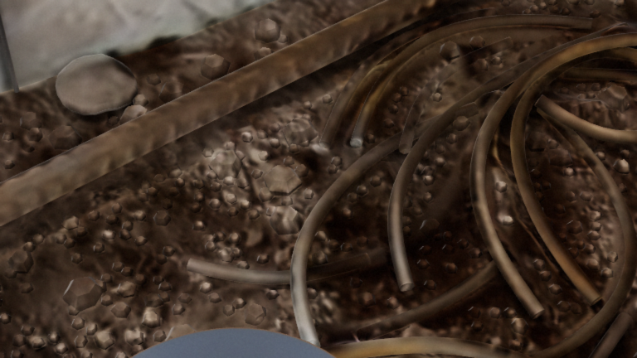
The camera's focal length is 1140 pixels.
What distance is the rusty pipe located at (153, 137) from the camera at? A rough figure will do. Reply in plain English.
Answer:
It's about 58 centimetres away.
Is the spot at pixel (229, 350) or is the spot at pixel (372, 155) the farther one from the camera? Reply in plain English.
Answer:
The spot at pixel (372, 155), by depth.
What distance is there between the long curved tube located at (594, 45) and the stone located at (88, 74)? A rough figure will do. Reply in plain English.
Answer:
Roughly 28 centimetres.
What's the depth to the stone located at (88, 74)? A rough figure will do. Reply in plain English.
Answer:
Approximately 62 centimetres.
